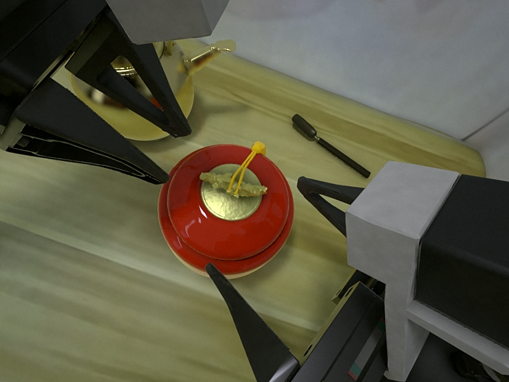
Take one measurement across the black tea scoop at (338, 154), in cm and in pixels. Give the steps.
Actual size ≈ 14.4 cm
Opposite edges: (292, 117), (367, 177)
Size in pixels = √((367 − 292)² + (177 − 117)²) = 96 px
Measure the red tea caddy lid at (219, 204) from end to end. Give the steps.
Actual size ≈ 9.9 cm
Opposite edges: (169, 217), (286, 187)
Size in pixels = √((286 − 169)² + (217 − 187)²) = 121 px
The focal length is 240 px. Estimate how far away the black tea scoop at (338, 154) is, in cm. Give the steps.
Depth = focal length × actual size ÷ size in pixels = 240 × 14.4 ÷ 96 = 36.0 cm
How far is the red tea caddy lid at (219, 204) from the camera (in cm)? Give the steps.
Depth = focal length × actual size ÷ size in pixels = 240 × 9.9 ÷ 121 = 19.6 cm
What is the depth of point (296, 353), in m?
0.256
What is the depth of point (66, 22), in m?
0.090
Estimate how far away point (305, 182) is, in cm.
18.4
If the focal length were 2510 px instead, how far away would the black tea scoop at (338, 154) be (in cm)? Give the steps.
Depth = focal length × actual size ÷ size in pixels = 2510 × 14.4 ÷ 96 = 376.5 cm
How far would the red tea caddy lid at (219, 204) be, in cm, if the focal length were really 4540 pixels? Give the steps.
Depth = focal length × actual size ÷ size in pixels = 4540 × 9.9 ÷ 121 = 371.5 cm
